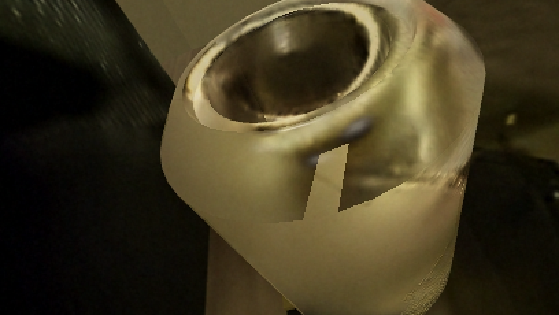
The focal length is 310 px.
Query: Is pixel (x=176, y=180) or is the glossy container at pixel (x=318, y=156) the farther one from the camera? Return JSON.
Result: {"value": "pixel (x=176, y=180)"}
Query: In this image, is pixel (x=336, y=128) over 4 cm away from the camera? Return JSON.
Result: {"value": true}
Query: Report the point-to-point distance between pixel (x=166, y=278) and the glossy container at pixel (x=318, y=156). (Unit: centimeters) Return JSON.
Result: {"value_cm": 20}
